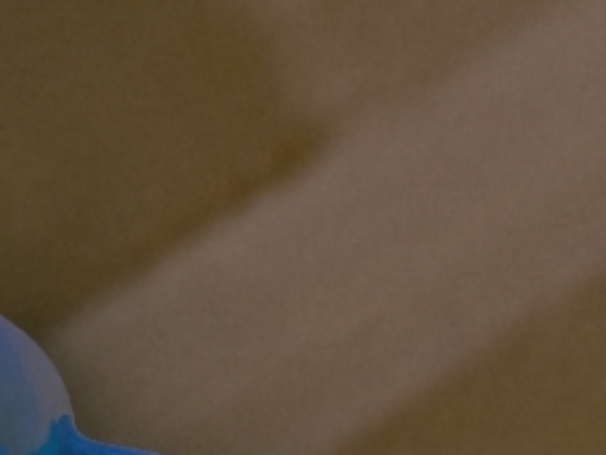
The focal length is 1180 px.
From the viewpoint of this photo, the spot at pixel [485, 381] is 240 millimetres away.
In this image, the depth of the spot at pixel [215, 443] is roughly 247 millimetres.
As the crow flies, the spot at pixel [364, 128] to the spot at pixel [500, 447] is 72 millimetres.
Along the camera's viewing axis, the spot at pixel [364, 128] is 248 millimetres out.
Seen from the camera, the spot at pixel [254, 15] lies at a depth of 253 millimetres.
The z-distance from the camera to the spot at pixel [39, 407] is 205 millimetres.
